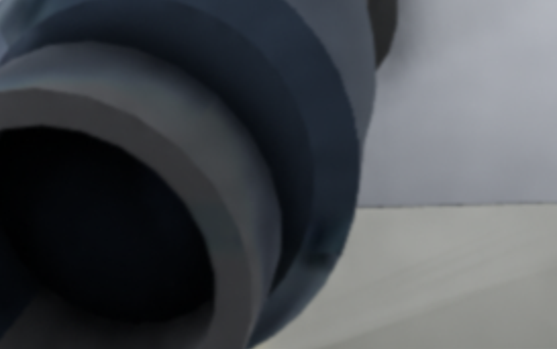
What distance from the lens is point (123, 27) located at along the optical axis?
0.359 ft

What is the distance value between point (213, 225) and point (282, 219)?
1.8 centimetres

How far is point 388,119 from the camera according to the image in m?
0.290

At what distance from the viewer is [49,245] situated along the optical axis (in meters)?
0.113

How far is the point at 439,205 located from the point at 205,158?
20.2cm

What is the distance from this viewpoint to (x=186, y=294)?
11.3 cm

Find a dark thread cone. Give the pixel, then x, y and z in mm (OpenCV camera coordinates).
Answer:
[127,80], at (-11, -7, 100)

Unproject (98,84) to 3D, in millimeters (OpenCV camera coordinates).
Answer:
(-13, -6, 96)

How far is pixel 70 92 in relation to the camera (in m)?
0.092

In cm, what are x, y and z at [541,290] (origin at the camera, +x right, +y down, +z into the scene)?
(5.9, 2.6, 29.5)

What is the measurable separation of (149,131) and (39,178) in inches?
0.88

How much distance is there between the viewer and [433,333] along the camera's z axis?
29.7 centimetres

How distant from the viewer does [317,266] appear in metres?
0.115

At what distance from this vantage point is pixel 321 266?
115 millimetres

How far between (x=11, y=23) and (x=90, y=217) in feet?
0.057
